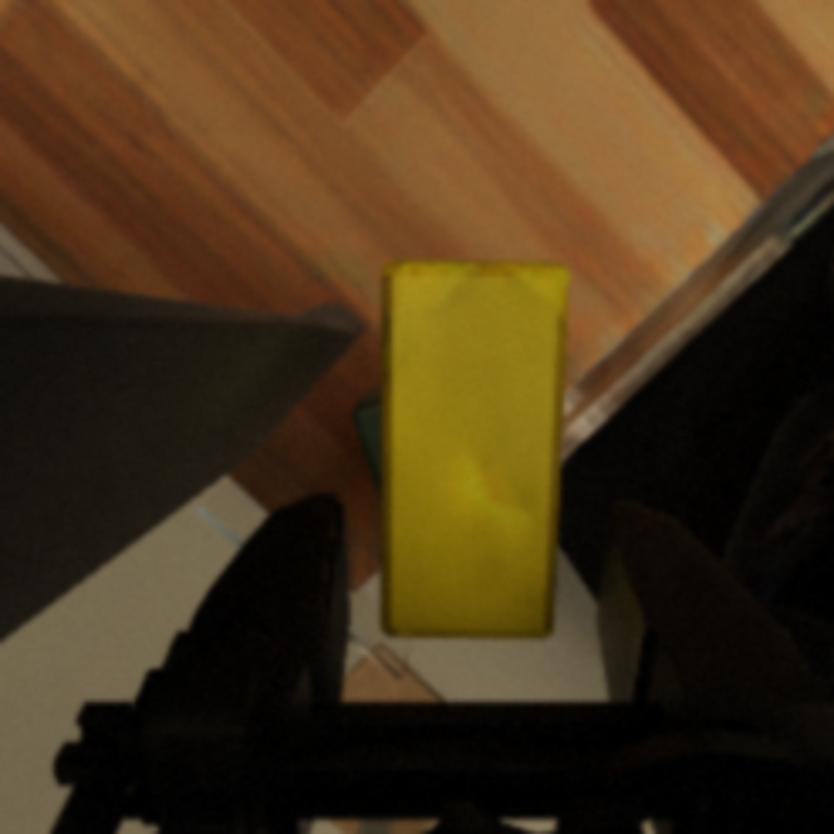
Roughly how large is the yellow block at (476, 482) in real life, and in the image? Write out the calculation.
Real span ≈ 5.9 cm
Opposite edges: (476, 260), (476, 638)
Span in pixels = 638 - 260 = 378 px
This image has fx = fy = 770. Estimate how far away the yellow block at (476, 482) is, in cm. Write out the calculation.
Distance = focal length * real span / span in pixels = 770 * 5.9 / 378 = 12.0 cm
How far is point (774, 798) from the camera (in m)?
0.076
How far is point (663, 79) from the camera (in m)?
0.186
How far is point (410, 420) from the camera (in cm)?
11.7
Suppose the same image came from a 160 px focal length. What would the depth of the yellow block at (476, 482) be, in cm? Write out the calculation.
Distance = focal length * real span / span in pixels = 160 * 5.9 / 378 = 2.5 cm
